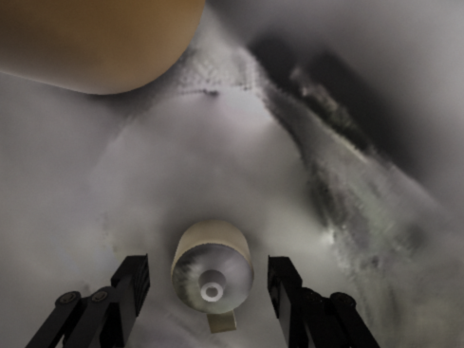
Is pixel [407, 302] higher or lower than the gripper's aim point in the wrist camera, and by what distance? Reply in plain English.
The vertical component of pixel [407, 302]'s offset from the gripper axis, in the wrist image, is 3.1 cm down.
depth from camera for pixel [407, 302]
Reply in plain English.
The camera is separated from pixel [407, 302] by 13.0 cm.
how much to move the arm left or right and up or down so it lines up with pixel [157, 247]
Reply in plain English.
Before approaching pixel [157, 247], the arm must first move 2.8 cm left and 0.2 cm up.
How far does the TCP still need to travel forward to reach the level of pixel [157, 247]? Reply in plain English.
The forward distance from the fingertips along the gripper's pointing direction to pixel [157, 247] is 1.6 cm.
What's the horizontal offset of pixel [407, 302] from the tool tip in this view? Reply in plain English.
The arm's lateral step to align the jaws with pixel [407, 302] is 10.9 cm right.
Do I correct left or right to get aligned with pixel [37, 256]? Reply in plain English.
To line up with pixel [37, 256], the gripper must shift left.
